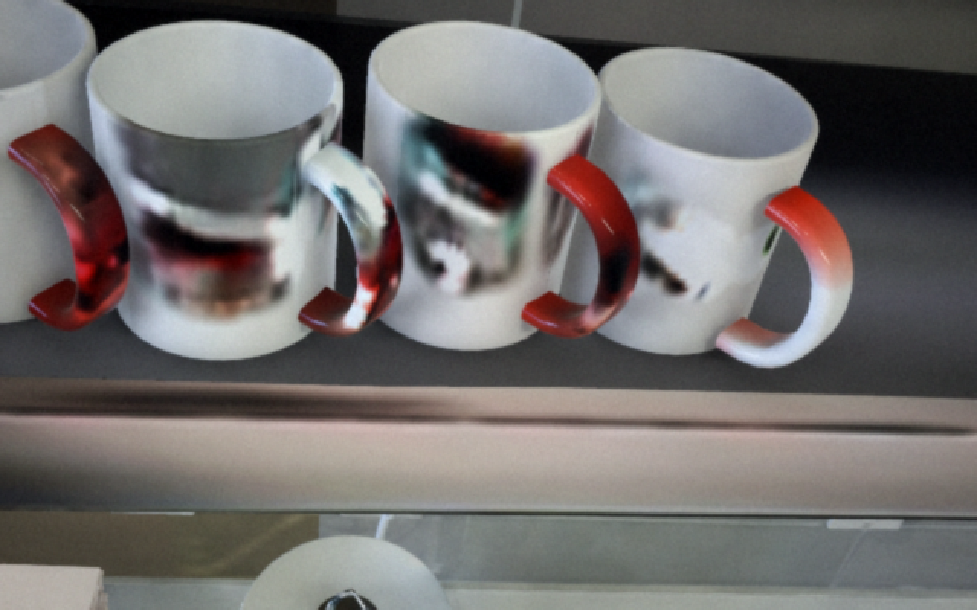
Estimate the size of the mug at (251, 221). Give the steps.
Physical span ~ 11.9 cm
Opposite edges: (224, 21), (270, 352)
Apparent span = sqrt((270 - 224)**2 + (352 - 21)**2) = 334 px
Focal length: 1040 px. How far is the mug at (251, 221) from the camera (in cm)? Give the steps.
Depth = focal length * physical span / apparent span = 1040 * 11.9 / 334 = 37.1 cm
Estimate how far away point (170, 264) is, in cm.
34.1
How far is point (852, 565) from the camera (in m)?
1.002
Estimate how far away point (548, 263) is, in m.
0.378
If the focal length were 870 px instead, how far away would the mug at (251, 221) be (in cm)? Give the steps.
Depth = focal length * physical span / apparent span = 870 * 11.9 / 334 = 31.0 cm
